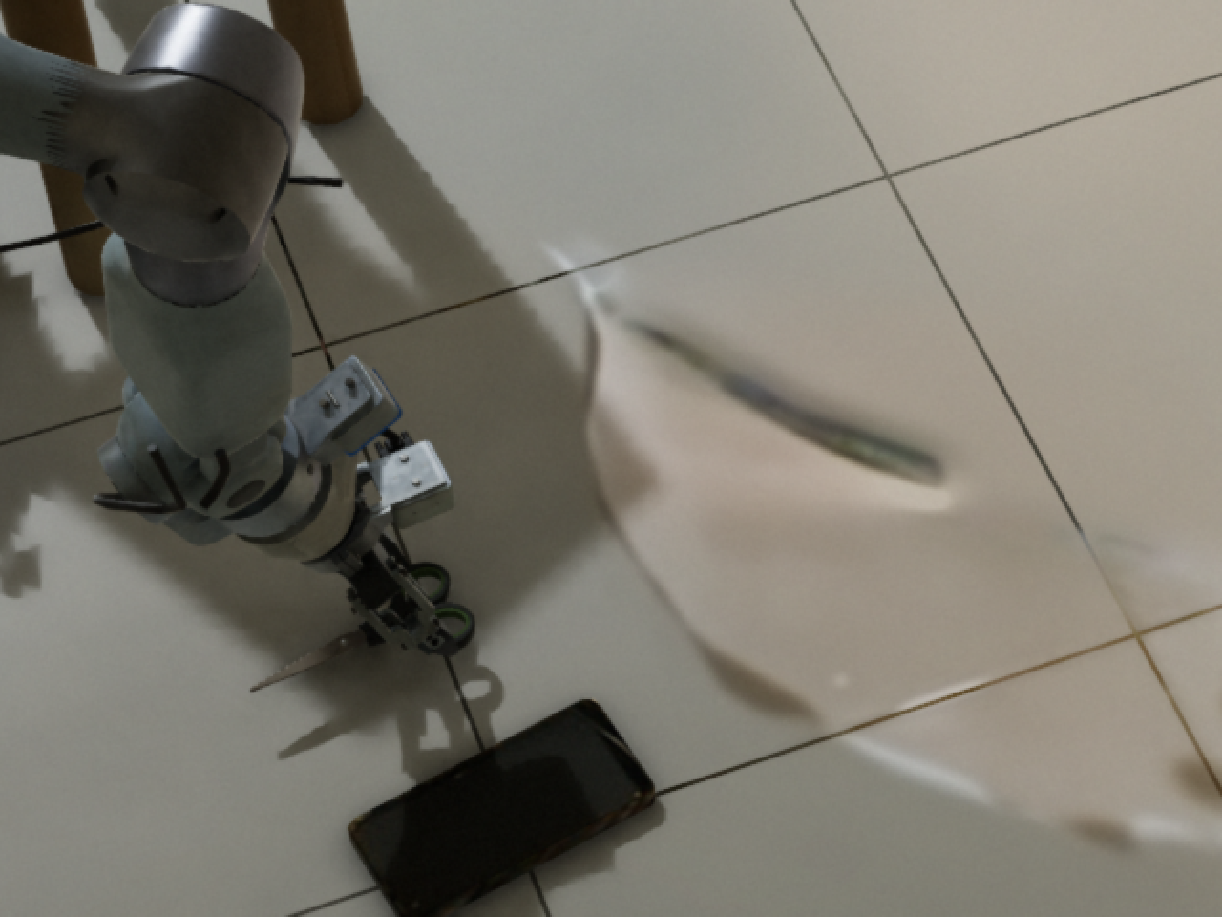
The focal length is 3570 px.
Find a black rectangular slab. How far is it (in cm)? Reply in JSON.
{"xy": [587, 759], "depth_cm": 229.5}
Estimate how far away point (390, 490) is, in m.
2.218
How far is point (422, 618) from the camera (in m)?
2.254
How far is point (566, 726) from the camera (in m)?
2.310
